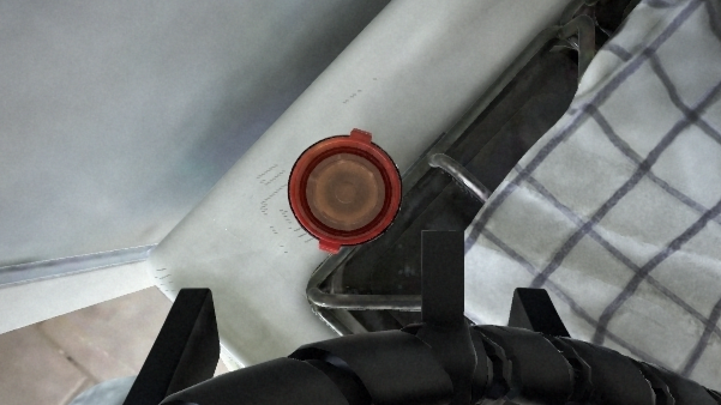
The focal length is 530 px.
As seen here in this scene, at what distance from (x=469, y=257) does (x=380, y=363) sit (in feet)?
0.649

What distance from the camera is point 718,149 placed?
0.823ft

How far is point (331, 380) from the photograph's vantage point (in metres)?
0.062

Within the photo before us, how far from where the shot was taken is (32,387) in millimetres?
1223

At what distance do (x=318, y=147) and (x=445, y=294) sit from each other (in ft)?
0.379

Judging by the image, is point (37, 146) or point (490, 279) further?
point (490, 279)

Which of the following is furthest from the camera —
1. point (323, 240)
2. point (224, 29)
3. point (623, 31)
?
point (623, 31)

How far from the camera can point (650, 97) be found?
257 mm

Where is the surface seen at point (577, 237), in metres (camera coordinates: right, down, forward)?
(0.106, 0.017, 0.258)

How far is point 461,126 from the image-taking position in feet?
0.977

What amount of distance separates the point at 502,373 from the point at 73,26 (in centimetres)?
16.0

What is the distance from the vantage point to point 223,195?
11.46 inches

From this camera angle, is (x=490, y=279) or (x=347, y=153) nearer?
(x=347, y=153)

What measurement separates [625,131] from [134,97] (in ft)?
0.740

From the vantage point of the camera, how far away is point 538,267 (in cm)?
25.3

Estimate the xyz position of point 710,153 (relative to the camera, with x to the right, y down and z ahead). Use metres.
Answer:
(0.166, -0.023, 0.252)

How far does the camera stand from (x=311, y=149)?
0.596 ft
